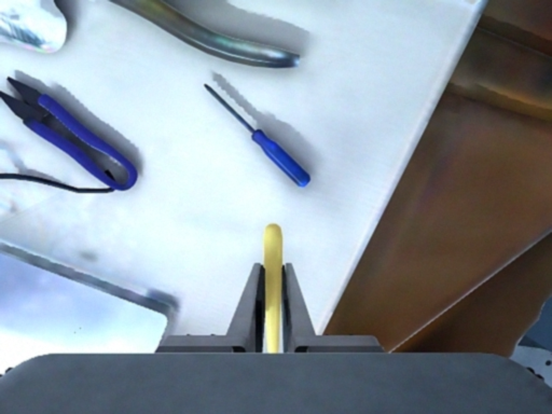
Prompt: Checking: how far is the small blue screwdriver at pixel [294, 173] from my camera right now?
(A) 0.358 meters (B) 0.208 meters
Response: B

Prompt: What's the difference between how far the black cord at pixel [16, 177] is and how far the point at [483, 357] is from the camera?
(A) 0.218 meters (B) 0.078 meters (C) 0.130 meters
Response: C

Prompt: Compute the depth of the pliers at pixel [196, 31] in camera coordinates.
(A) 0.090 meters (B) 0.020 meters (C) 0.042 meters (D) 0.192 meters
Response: D

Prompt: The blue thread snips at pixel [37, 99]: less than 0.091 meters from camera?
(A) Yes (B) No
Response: B

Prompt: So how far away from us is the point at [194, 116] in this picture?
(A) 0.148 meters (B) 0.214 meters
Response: B

